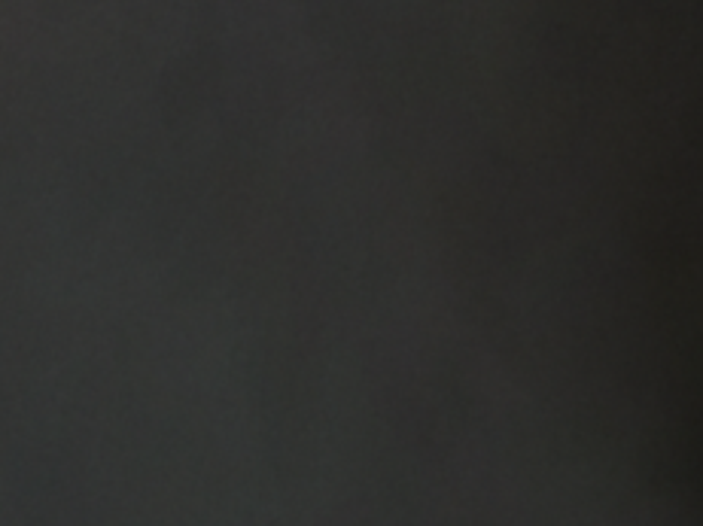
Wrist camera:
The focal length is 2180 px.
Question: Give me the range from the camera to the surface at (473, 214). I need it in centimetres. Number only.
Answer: 23.1

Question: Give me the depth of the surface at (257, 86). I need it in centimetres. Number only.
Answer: 26.8

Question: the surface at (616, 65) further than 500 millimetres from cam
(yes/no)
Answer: no

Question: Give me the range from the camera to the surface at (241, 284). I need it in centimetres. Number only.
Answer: 24.8

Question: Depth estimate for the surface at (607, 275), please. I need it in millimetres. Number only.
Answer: 214

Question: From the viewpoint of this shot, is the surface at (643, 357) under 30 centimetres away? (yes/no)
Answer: yes

